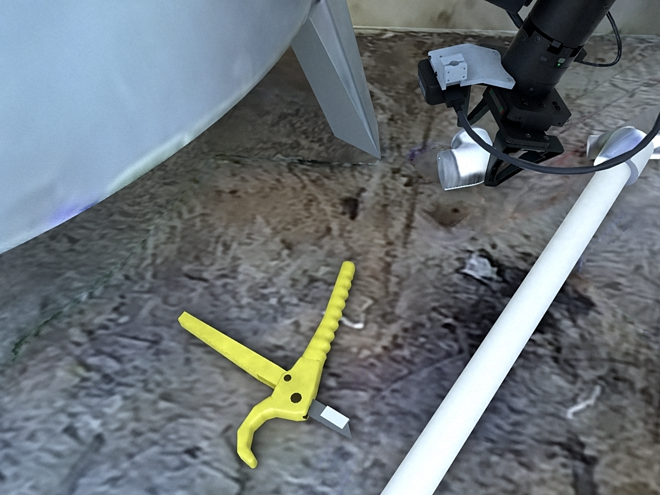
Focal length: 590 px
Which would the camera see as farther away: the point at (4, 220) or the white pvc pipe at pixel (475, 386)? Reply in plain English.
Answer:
Probably the white pvc pipe at pixel (475, 386).
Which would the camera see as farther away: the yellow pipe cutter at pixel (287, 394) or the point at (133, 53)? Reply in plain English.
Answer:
Probably the yellow pipe cutter at pixel (287, 394).
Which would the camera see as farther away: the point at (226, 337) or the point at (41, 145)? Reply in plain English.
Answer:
Probably the point at (226, 337).
